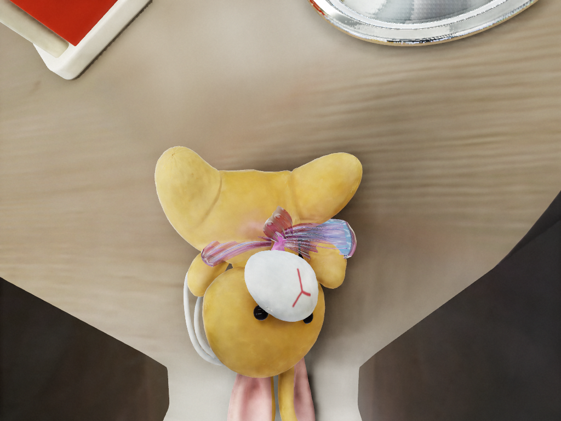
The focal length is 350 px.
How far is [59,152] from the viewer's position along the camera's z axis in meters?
0.161

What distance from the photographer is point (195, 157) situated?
8.8cm

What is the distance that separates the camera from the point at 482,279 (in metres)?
0.039

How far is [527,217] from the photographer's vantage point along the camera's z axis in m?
0.099

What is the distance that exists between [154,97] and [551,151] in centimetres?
14.4

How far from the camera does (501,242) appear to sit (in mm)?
100

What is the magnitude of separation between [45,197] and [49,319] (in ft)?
0.446

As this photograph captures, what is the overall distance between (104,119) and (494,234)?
0.159 metres

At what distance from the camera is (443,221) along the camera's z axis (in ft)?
0.346

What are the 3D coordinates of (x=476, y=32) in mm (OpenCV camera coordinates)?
(61, -56, 109)

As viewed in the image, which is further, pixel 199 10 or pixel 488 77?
pixel 199 10

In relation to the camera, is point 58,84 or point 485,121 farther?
point 58,84

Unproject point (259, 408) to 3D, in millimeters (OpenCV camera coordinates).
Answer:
(-6, 55, 97)

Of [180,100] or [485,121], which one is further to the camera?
[180,100]

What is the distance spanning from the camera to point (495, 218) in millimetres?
101

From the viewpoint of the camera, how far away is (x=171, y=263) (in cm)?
13.2

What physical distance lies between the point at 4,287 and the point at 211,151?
0.100 meters
